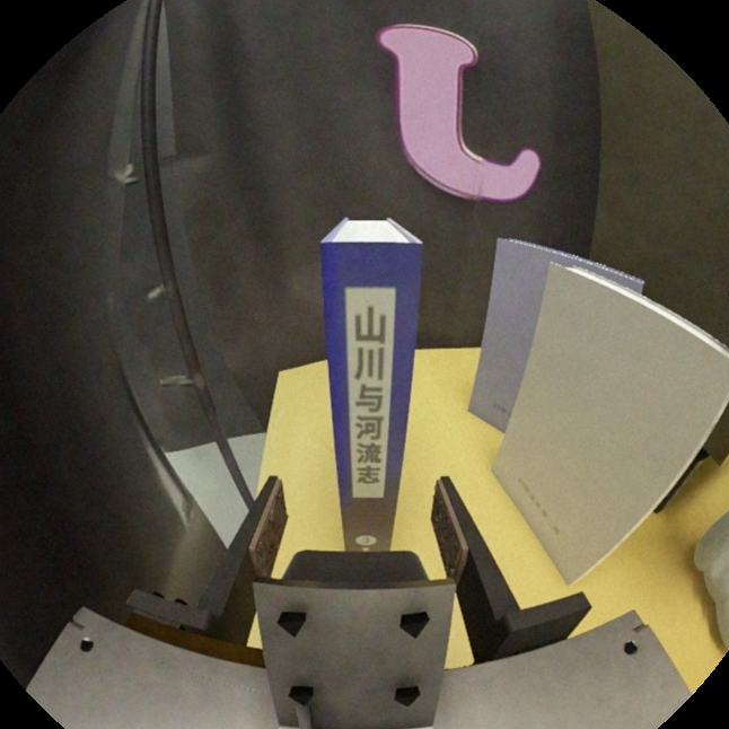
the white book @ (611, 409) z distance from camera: 17.5 centimetres
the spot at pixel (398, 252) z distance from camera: 10.4 centimetres
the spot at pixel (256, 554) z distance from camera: 8.7 centimetres
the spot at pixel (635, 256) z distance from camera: 27.8 centimetres
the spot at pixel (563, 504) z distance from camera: 22.2 centimetres
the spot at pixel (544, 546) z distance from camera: 24.2 centimetres
